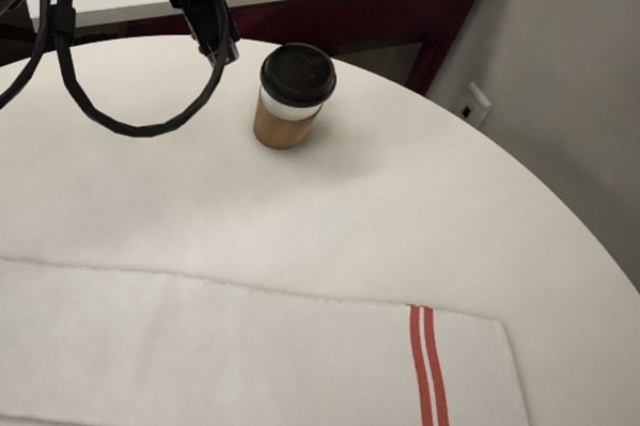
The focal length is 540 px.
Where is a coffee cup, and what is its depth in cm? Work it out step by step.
Pixel: (281, 125)
Endpoints: (255, 113), (308, 130)
Span in pixels = sqrt((308 - 255)**2 + (130 - 113)**2) = 56 px
Physical span ~ 6.3 cm
Depth = focal length * physical span / span in pixels = 540 * 6.3 / 56 = 60.8 cm
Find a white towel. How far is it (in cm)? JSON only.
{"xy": [14, 364], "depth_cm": 44.7}
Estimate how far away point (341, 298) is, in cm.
51.9
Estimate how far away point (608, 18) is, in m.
0.779
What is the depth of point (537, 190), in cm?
62.7
